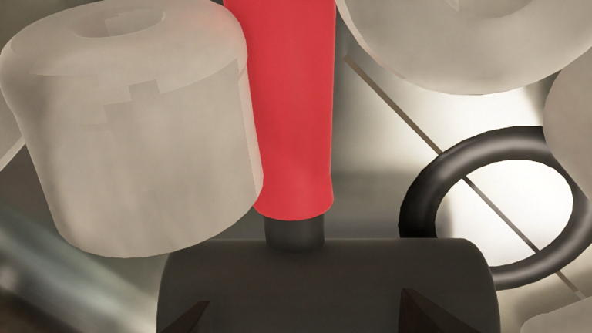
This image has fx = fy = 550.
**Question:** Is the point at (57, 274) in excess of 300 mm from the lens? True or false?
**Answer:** false

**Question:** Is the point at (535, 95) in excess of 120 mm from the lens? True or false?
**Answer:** true

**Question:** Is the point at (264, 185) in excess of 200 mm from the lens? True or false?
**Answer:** false

